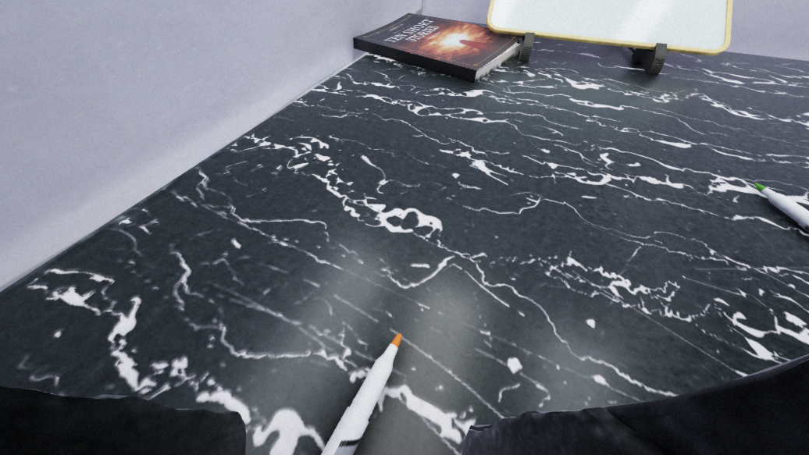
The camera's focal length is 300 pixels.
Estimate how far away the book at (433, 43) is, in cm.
46.3
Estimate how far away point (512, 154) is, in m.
0.256
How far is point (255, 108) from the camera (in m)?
0.313
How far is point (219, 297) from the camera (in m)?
0.158
